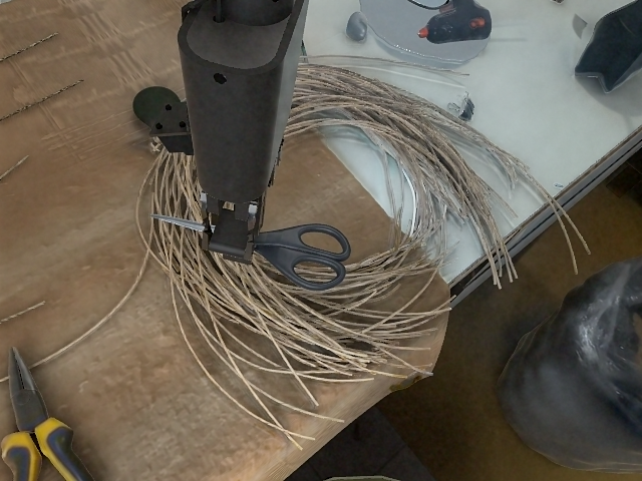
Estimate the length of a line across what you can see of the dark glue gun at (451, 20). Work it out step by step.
Actual size ≈ 9.2 cm
Edge pixels: (427, 23), (490, 17)
Size in pixels = √((490 - 427)² + (23 - 17)²) = 63 px
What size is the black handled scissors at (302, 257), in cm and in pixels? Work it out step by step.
Actual size ≈ 6.9 cm
Edge pixels: (264, 257), (348, 257)
Size in pixels = 348 - 264 = 84 px
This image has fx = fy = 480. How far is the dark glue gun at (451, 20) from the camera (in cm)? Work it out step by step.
Depth = focal length · actual size / size in pixels = 480 · 9.2 / 63 = 70.1 cm
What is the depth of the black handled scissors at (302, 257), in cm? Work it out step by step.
Depth = focal length · actual size / size in pixels = 480 · 6.9 / 84 = 39.4 cm
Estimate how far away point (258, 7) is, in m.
0.196
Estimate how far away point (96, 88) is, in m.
0.534
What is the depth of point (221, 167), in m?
0.240
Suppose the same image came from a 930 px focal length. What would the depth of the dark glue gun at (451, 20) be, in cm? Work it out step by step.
Depth = focal length · actual size / size in pixels = 930 · 9.2 / 63 = 135.8 cm
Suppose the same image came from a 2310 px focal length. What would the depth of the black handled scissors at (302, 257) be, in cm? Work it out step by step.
Depth = focal length · actual size / size in pixels = 2310 · 6.9 / 84 = 189.8 cm
